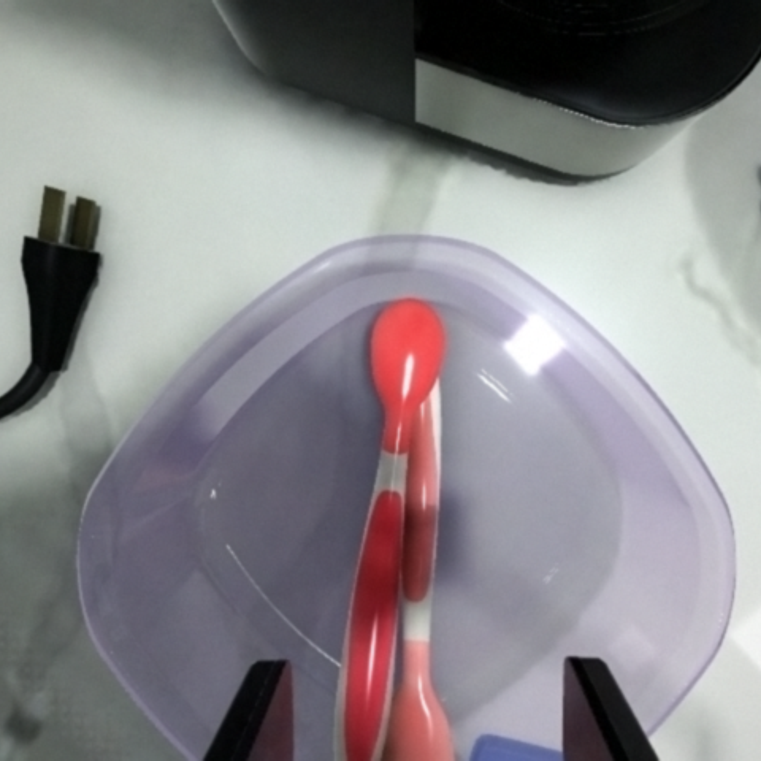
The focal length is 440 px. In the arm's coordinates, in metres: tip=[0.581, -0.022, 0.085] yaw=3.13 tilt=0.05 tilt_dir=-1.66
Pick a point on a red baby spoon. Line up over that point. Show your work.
Red baby spoon: at (357, 736)
Where the gripper would land: (423, 529)
Error right in the image: about -0.019 m
Error up in the image: about -0.055 m
Image right, in the arm's axes = (cos(yaw), sin(yaw)) = (cos(3.13), sin(3.13)) = (-1.000, 0.012)
Image up, in the arm's axes = (-sin(yaw), cos(yaw)) = (-0.012, -1.000)
Move = error right * image right + error up * image up = -0.019 * (-1.000, 0.012) + (-0.055) * (-0.012, -1.000) = (0.020, 0.055) m
New position = tip + move = (0.581, -0.022) + (0.020, 0.055) = (0.601, 0.033) m
Distance to move = sqrt(0.020^2 + 0.055^2) = 0.059 m
Lined up before moving (within 0.02 m)? 0.059 >= 0.02, so no
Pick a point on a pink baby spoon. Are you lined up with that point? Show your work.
Pink baby spoon: at (428, 722)
Where the gripper would land: (423, 529)
Error right in the image: about 0.002 m
Error up in the image: about -0.055 m
Image right, in the arm's axes = (cos(yaw), sin(yaw)) = (cos(3.13), sin(3.13)) = (-1.000, 0.012)
Image up, in the arm's axes = (-sin(yaw), cos(yaw)) = (-0.012, -1.000)
Move = error right * image right + error up * image up = 0.002 * (-1.000, 0.012) + (-0.055) * (-0.012, -1.000) = (-0.001, 0.055) m
New position = tip + move = (0.581, -0.022) + (-0.001, 0.055) = (0.580, 0.033) m
Distance to move = sqrt((-0.001)^2 + 0.055^2) = 0.055 m
Lined up (within 0.02 m)? 0.055 >= 0.02, so no
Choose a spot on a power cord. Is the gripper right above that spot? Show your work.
Power cord: at (54, 284)
Where the gripper would land: (423, 529)
Error right in the image: about -0.121 m
Error up in the image: about 0.082 m
Image right, in the arm's axes = (cos(yaw), sin(yaw)) = (cos(3.13), sin(3.13)) = (-1.000, 0.012)
Image up, in the arm's axes = (-sin(yaw), cos(yaw)) = (-0.012, -1.000)
Move = error right * image right + error up * image up = -0.121 * (-1.000, 0.012) + 0.082 * (-0.012, -1.000) = (0.120, -0.083) m
New position = tip + move = (0.581, -0.022) + (0.120, -0.083) = (0.701, -0.105) m
Distance to move = sqrt(0.120^2 + (-0.083)^2) = 0.146 m
Lined up (within 0.02 m)? 0.146 >= 0.02, so no
